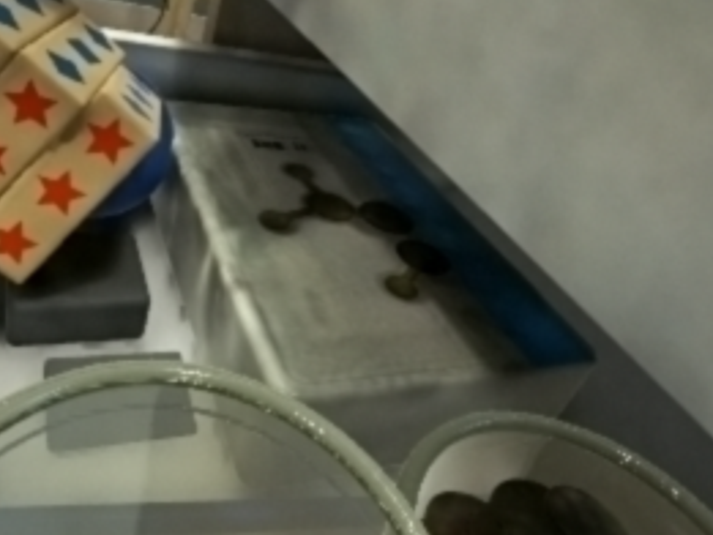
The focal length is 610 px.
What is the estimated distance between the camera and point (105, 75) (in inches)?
6.21

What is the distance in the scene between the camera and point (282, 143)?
25.6 centimetres

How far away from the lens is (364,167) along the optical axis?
262 millimetres

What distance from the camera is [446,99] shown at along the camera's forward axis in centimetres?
13.4

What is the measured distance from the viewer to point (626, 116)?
9.8cm

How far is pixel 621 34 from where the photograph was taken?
0.098m

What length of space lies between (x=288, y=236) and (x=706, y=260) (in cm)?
13.2

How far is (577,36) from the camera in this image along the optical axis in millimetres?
105

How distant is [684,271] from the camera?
0.092 m

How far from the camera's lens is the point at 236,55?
0.858 ft

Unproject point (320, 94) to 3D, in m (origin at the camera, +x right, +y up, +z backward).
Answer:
(-0.022, 0.088, -0.292)

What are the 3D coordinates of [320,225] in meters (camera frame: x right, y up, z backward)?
(-0.016, 0.017, -0.212)

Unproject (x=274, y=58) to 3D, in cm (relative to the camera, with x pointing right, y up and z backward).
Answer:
(-4.3, 10.1, -27.6)
